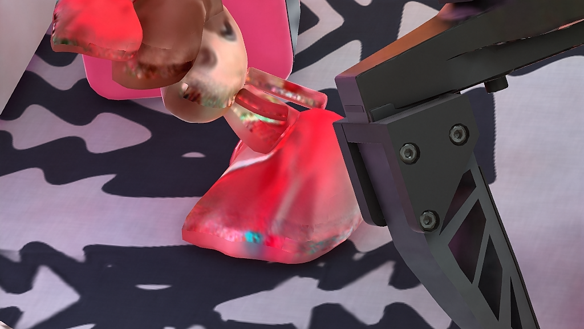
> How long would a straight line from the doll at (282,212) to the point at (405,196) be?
0.13 metres
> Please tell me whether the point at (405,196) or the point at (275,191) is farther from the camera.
the point at (275,191)
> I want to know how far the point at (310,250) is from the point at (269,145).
0.04 metres
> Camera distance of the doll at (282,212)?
0.71 metres
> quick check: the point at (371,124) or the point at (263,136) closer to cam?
the point at (371,124)
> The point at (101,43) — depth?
0.69 metres
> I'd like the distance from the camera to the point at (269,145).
0.72 metres
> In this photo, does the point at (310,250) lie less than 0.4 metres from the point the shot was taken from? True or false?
false
